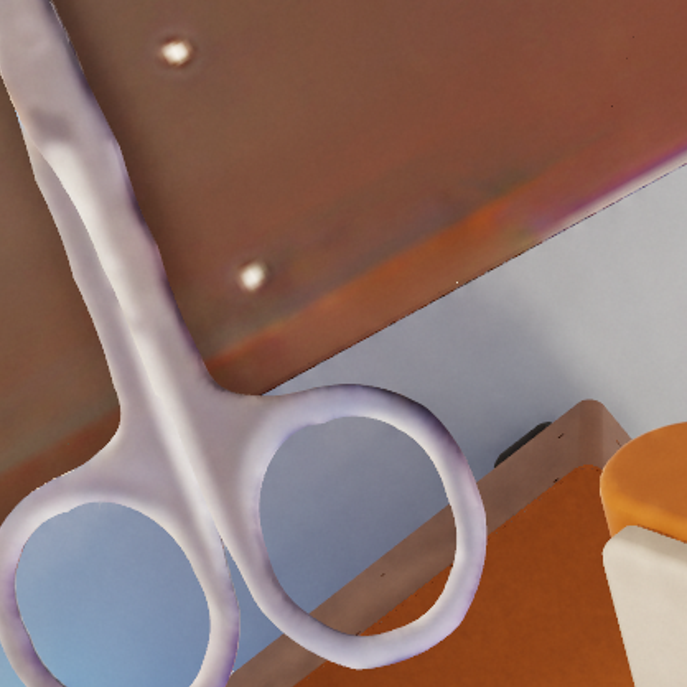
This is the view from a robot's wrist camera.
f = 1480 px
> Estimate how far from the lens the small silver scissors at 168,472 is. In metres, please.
0.144
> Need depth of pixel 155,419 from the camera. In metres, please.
0.144
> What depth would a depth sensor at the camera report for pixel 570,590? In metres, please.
0.755
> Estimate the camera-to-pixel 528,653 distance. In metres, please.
0.765
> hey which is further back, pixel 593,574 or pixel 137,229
pixel 593,574
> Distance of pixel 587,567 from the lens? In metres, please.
0.752
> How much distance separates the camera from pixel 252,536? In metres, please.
0.144
